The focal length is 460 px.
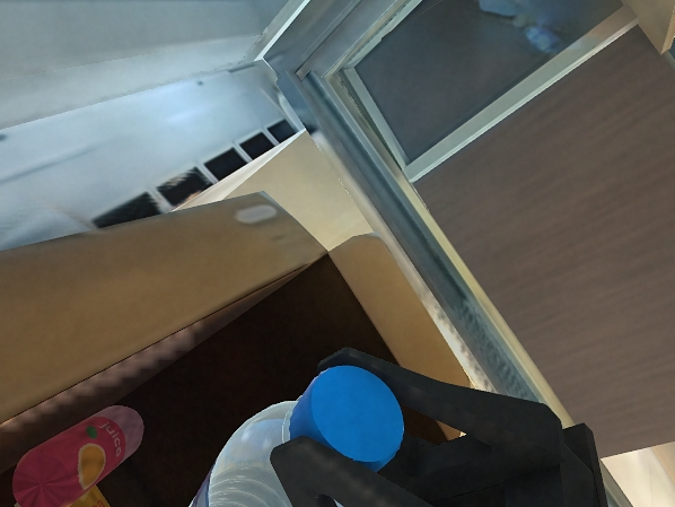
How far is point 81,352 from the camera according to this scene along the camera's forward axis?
17.3 centimetres

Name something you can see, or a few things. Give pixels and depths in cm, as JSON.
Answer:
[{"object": "pink drink can", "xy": [84, 456], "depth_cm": 36.8}]

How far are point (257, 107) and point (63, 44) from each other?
19.7 centimetres

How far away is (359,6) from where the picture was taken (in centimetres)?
40.2

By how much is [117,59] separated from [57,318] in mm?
169

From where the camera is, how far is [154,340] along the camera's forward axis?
19.3 centimetres

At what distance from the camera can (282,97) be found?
464mm

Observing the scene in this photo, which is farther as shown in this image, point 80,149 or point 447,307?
point 447,307

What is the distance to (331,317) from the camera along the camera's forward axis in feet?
1.08

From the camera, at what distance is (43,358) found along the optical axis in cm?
16.4

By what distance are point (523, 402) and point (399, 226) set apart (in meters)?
0.29

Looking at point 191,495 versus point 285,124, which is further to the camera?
point 191,495

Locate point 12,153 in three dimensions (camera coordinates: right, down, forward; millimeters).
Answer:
(-164, -51, 232)

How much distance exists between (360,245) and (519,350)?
202mm

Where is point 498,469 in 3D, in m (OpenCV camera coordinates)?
(0.053, 0.071, 0.152)

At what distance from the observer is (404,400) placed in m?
0.14

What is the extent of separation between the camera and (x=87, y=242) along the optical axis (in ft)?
0.71

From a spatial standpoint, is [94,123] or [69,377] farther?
[94,123]
